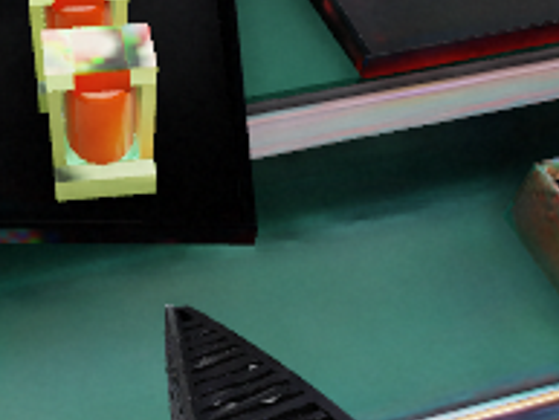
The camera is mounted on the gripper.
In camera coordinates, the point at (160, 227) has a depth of 0.239 m.
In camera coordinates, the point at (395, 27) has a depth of 0.328 m.
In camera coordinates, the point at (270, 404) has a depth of 0.122 m.
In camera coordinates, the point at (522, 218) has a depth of 0.506 m.
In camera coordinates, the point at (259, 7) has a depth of 0.331 m.
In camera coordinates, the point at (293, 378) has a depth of 0.129 m.
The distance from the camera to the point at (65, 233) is 0.235 m.
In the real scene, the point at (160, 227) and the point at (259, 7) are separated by 0.133 m, point to point.
